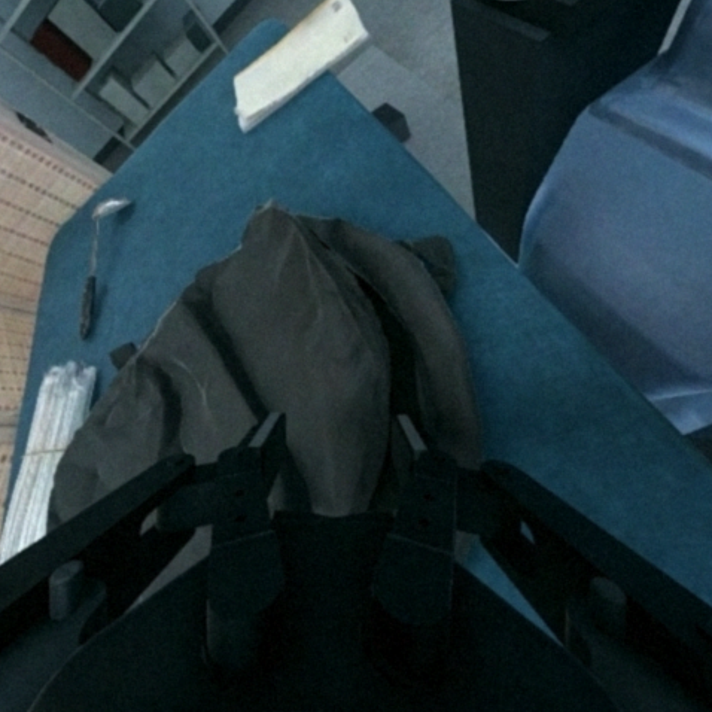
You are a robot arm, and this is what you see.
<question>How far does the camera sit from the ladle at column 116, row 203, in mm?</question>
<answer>Somewhere near 438 millimetres.</answer>
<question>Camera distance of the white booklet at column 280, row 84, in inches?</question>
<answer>About 14 inches.</answer>
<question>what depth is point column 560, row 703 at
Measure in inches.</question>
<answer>Maybe 2 inches.</answer>
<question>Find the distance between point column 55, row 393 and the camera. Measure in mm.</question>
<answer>Its depth is about 348 millimetres.</answer>
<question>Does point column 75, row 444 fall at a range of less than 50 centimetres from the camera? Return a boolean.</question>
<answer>true</answer>
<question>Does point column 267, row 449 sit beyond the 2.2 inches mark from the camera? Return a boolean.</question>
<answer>true</answer>
